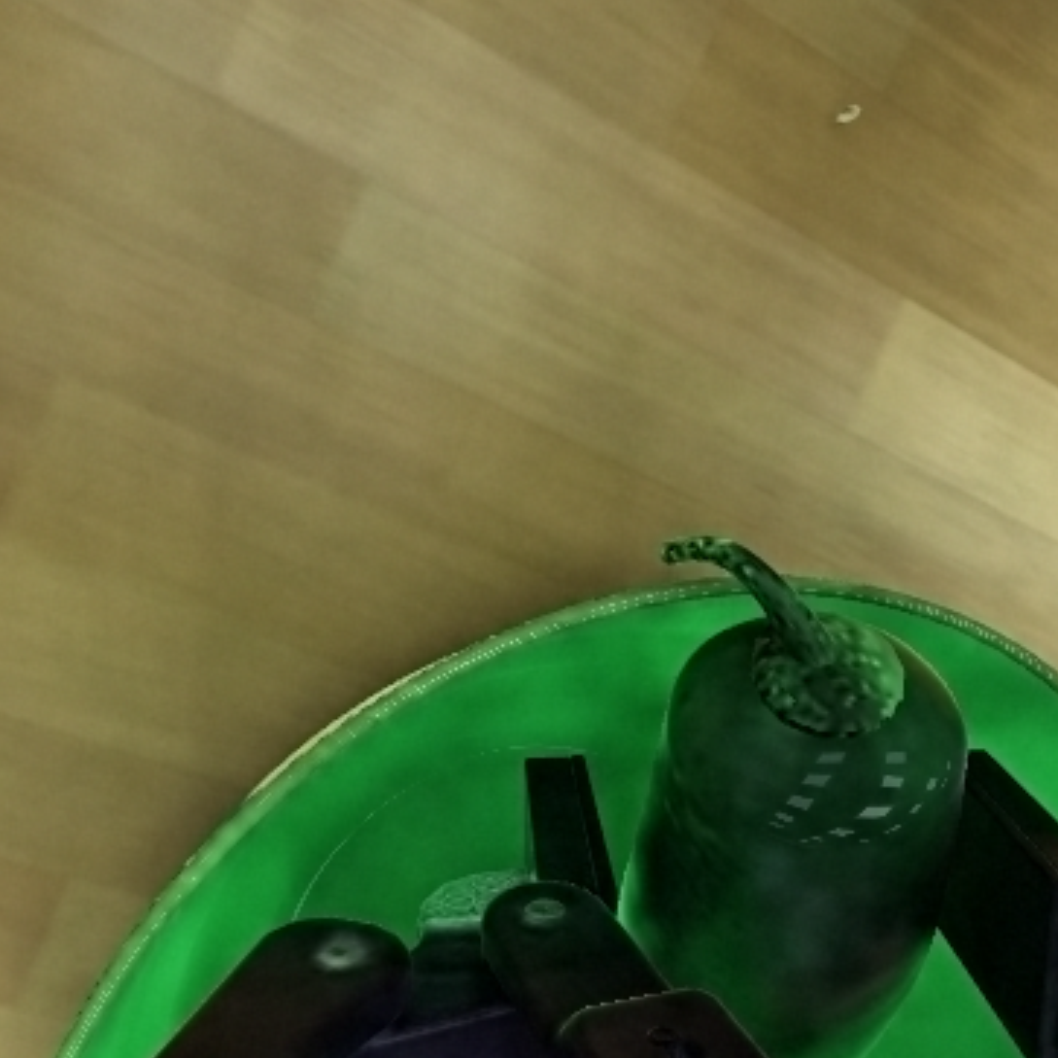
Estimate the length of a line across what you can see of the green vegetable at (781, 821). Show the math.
True size ≈ 3.2 cm
Edges: (644, 806), (955, 842)
Apparent size = √((955 − 644)² + (842 − 806)²) = 313 px
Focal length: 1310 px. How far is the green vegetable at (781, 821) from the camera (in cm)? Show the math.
Depth = focal length × true size / apparent size = 1310 × 3.2 / 313 = 13.4 cm
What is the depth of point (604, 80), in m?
0.193
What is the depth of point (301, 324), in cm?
18.4
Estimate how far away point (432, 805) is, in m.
0.202
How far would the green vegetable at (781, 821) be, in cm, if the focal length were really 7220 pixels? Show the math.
Depth = focal length × true size / apparent size = 7220 × 3.2 / 313 = 73.8 cm
